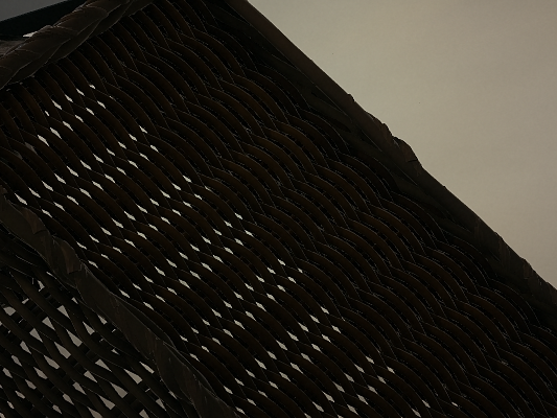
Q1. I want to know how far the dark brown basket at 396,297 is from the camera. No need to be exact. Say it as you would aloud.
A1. seventy centimetres

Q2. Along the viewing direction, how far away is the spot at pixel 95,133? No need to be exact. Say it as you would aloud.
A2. sixty-nine centimetres

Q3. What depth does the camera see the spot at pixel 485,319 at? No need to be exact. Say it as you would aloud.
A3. seventy-one centimetres

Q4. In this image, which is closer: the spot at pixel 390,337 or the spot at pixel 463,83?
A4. the spot at pixel 390,337

